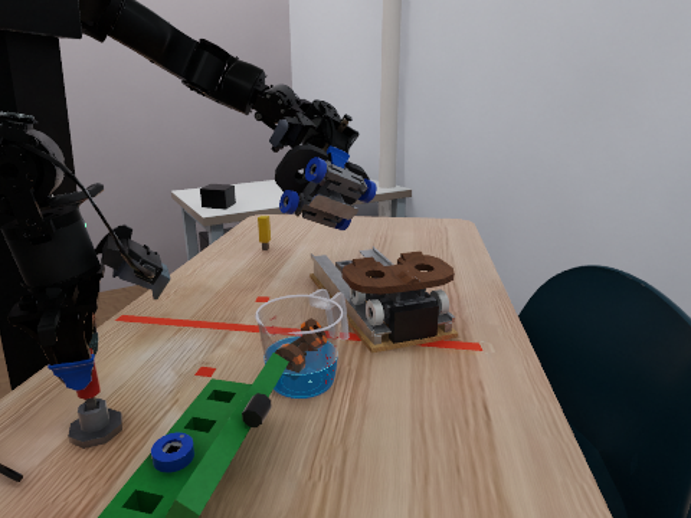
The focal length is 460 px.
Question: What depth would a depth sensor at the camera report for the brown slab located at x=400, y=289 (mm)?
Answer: 563 millimeters

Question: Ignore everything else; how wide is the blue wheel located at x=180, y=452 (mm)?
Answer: 32 millimeters

